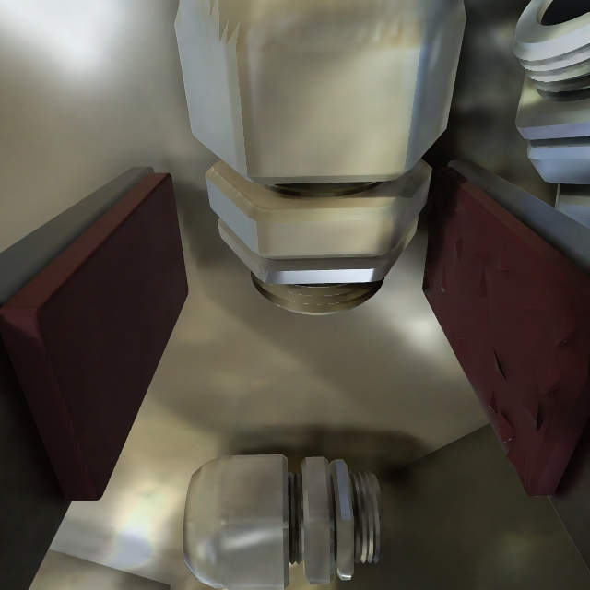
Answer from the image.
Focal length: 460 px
**Question:** How far to the left or right of where the gripper is pointing is the point at <25, 165>?
A. 5 cm right
B. 5 cm left
**Answer:** B.

**Question:** If the gripper were to line up with the point at <418, 425>, would it shift left or right?
A. left
B. right
**Answer:** B.

**Question:** Tell me the end-effector-frame translation to the point at <157, 493>.
A. 4 cm right, then 9 cm down, then 2 cm forward
B. 4 cm right, then 9 cm up, then 2 cm forward
C. 4 cm left, then 9 cm up, then 2 cm forward
D. 4 cm left, then 9 cm down, then 2 cm forward
**Answer:** D.

